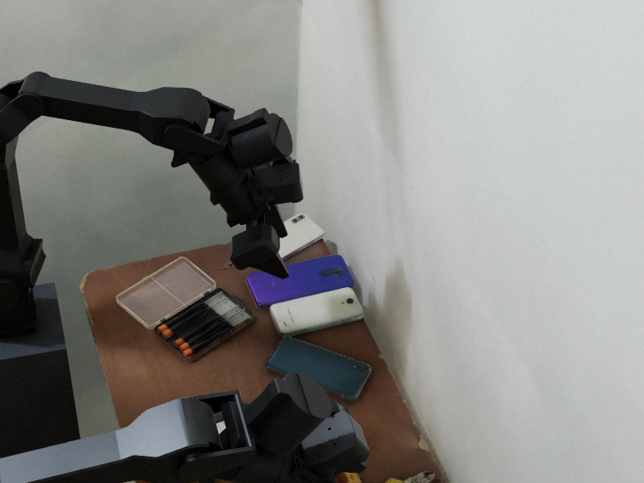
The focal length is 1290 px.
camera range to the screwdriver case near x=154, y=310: 6.4 feet
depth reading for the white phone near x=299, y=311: 6.4 feet
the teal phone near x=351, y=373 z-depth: 6.1 feet
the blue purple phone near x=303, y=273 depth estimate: 6.6 feet
